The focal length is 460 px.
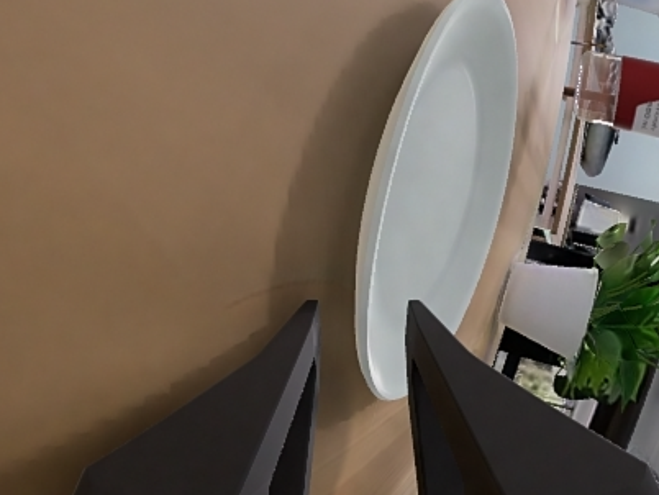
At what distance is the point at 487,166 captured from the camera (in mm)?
212

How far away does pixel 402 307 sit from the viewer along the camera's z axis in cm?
17.2

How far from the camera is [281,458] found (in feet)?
0.31

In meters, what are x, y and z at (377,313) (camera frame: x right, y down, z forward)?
(0.015, 0.021, 0.147)

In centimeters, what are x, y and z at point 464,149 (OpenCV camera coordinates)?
(5.7, -4.0, 18.6)

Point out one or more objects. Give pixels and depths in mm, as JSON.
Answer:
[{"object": "white plate", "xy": [476, 81], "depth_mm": 172}, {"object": "water bottle", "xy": [658, 99], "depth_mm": 278}, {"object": "potted plant", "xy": [543, 307], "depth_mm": 422}]

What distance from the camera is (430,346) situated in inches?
3.31

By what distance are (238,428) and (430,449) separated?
5.2 cm

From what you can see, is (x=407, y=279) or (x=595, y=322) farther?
(x=595, y=322)

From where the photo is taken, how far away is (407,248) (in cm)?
15.7

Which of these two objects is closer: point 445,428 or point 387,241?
point 445,428

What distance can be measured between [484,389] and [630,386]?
415 millimetres

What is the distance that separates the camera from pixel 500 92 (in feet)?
0.62

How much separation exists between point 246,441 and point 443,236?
0.15 metres

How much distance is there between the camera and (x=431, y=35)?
99 mm

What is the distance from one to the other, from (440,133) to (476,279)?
3.80 inches

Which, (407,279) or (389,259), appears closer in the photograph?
(389,259)

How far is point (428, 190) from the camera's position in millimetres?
160
